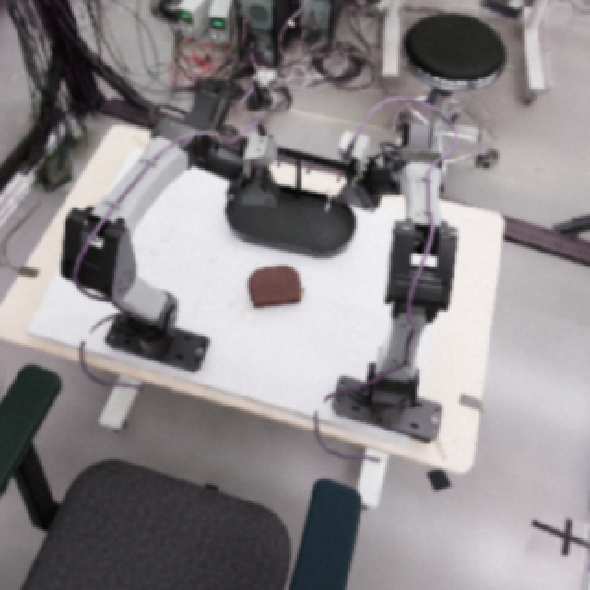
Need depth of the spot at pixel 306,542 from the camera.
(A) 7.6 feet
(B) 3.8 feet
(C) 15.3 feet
(B) 3.8 feet
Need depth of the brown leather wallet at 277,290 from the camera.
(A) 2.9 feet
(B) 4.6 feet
(B) 4.6 feet
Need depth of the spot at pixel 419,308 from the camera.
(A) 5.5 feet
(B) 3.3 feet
(B) 3.3 feet
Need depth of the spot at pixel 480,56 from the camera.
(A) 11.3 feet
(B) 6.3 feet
(B) 6.3 feet
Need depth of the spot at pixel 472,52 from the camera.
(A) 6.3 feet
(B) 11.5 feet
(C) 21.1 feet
(A) 6.3 feet
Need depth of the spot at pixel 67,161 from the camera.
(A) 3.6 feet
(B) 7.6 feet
(B) 7.6 feet
